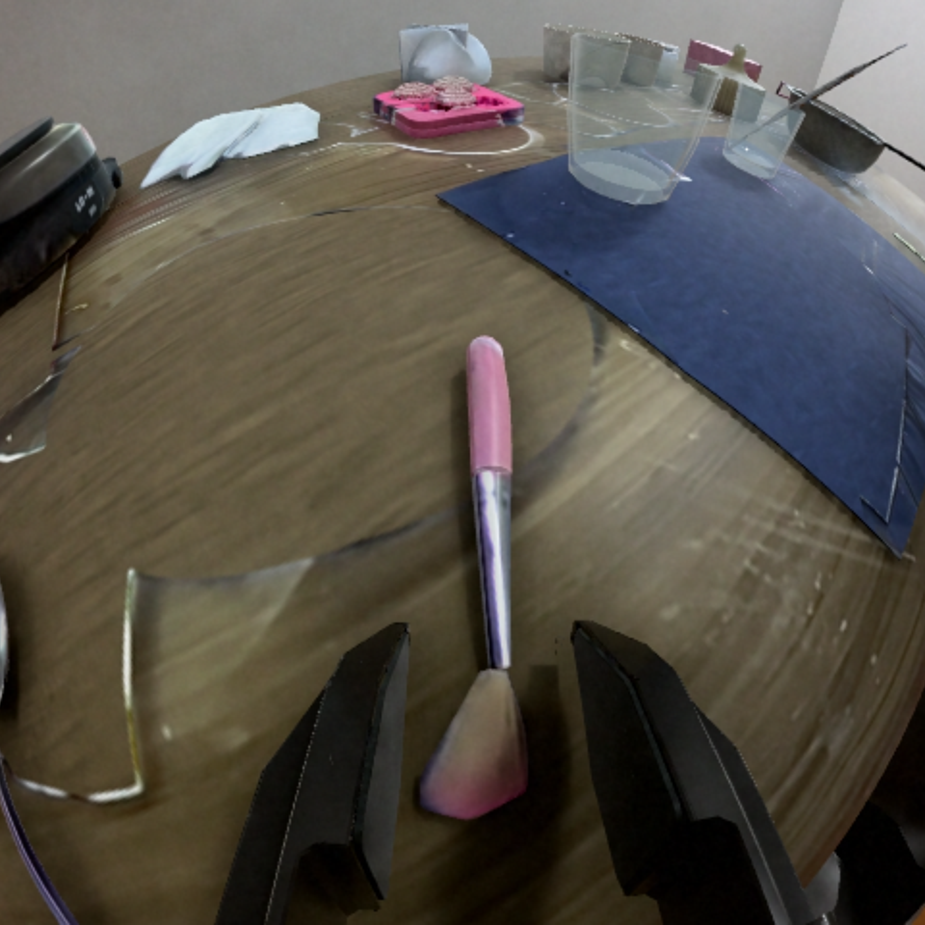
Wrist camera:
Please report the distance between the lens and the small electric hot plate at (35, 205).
14.7 centimeters
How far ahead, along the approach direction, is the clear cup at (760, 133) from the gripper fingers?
20.1 centimeters
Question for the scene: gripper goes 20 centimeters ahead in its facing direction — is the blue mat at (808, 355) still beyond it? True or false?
false
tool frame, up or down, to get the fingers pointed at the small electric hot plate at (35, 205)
up
